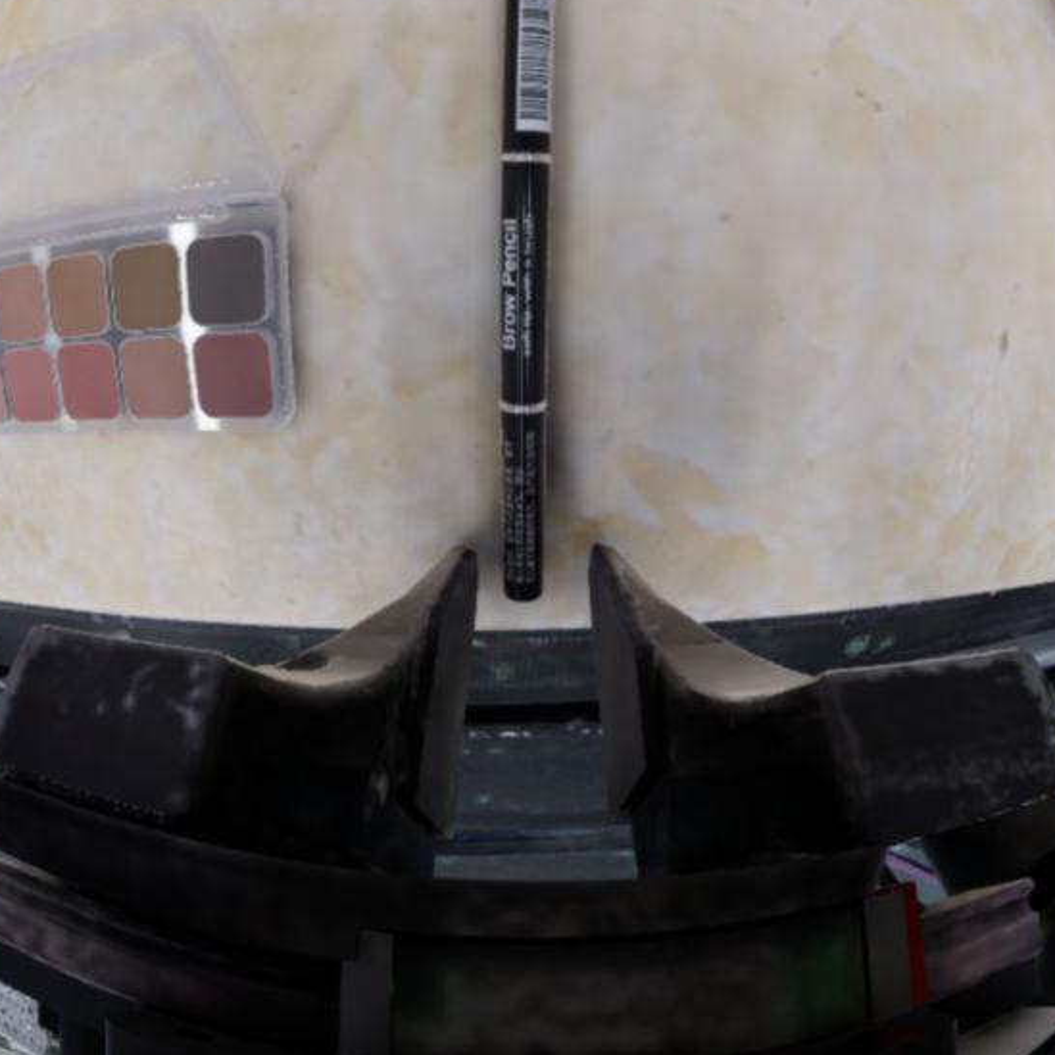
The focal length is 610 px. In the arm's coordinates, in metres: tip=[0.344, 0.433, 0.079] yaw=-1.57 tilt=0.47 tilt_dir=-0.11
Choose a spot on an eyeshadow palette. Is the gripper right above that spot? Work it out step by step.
Eyeshadow palette: at (104, 266)
Spot straight below the gripper: (531, 532)
Offset right in the image ~ -0.098 m
Offset up in the image ~ 0.071 m
Image right, in the arm's axes = (cos(yaw), sin(yaw)) = (cos(-1.57), sin(-1.57)) = (0.001, -1.000)
Image up, in the arm's axes = (-sin(yaw), cos(yaw)) = (1.000, 0.001)
Move = offset right * image right + offset up * image up = -0.098 * (0.001, -1.000) + 0.071 * (1.000, 0.001) = (0.071, 0.098) m
New position = tip + move = (0.344, 0.433) + (0.071, 0.098) = (0.415, 0.531) m
Distance to move = sqrt(0.071**2 + 0.098**2) = 0.121 m
Lined up (within 0.02 m)? 0.121 >= 0.02, so no
